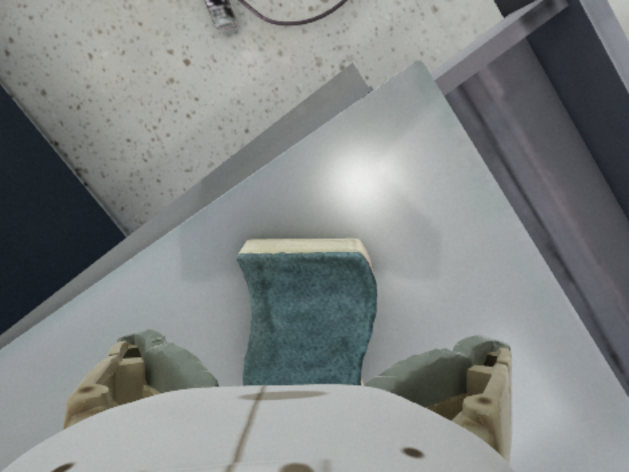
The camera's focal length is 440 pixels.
Distance of the point at <519, 324> from the lens? -> Approx. 264mm.
Could you tell me how far apart the point at <237, 412> and the banded cylinder at <219, 4> really are? -> Approx. 1067mm.
I want the one farther from the camera, the point at <499, 230> or the banded cylinder at <219, 4>. -> The banded cylinder at <219, 4>.
Check whether the point at <160, 364> lies at a greater depth than the point at <592, 255>. -> Nope.
Checking: how far is the point at <520, 228> from my camera right now? -> Approx. 246mm.
quick q: the point at <237, 412> farther from cam than the point at <609, 356>? -> Nope.
